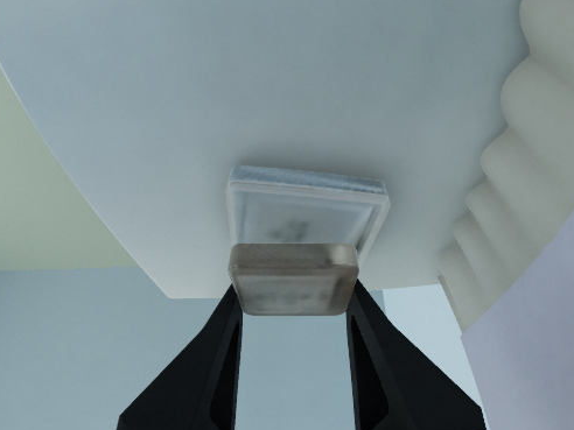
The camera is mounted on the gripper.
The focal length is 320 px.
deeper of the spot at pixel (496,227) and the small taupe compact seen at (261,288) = spot at pixel (496,227)
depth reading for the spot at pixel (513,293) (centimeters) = 12.9
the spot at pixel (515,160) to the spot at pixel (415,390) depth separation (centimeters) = 4.9
